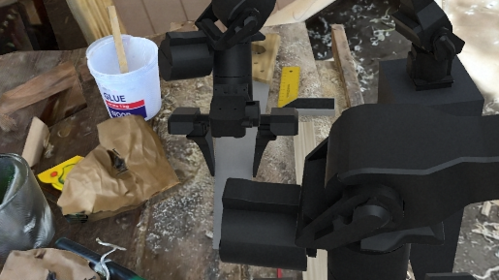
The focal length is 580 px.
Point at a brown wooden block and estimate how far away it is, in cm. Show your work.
Position in the image: (44, 92)
Edges: (29, 80), (52, 125)
Apparent span = √((52 - 29)² + (125 - 80)²) = 51 px
Physical span ≈ 9.8 cm
Depth = focal length × physical span / apparent span = 580 × 9.8 / 51 = 111.5 cm
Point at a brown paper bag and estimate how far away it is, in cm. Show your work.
Position in the image: (146, 172)
Edges: (60, 194), (161, 143)
Apparent span = √((161 - 60)² + (194 - 143)²) = 113 px
Physical span ≈ 17.7 cm
Depth = focal length × physical span / apparent span = 580 × 17.7 / 113 = 90.8 cm
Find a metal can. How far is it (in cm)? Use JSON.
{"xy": [27, 222], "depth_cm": 79.5}
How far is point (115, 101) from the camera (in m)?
1.00
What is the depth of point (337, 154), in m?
0.35
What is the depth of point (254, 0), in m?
0.76
